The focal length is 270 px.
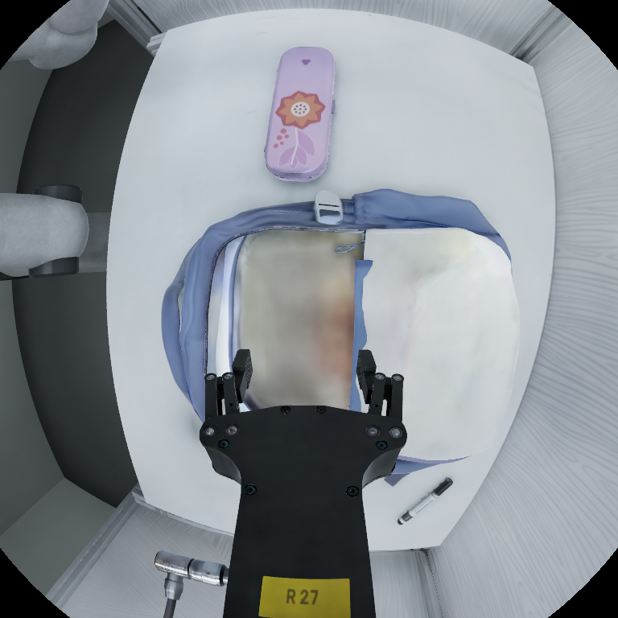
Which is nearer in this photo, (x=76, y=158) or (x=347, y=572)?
(x=347, y=572)

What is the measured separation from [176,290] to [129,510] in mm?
683

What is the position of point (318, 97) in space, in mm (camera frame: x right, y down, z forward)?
(12, -273, 273)

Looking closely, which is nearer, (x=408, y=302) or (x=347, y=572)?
(x=347, y=572)

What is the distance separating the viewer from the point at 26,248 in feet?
0.731

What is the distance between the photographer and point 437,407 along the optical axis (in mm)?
257

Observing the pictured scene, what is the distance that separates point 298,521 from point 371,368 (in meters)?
0.097

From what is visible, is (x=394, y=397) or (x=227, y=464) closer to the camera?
(x=227, y=464)

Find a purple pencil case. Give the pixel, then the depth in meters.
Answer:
[305,146], 0.287 meters

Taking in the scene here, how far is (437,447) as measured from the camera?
0.254m

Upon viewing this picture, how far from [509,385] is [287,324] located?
0.282 metres

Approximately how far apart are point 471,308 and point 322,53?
390mm

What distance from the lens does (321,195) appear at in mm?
294

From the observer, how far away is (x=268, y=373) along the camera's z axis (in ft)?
1.209

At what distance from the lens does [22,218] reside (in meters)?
0.200

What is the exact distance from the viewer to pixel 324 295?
13.57 inches

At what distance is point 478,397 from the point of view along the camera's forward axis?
0.236 m

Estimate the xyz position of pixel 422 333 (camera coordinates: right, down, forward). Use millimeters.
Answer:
(115, 25, 258)
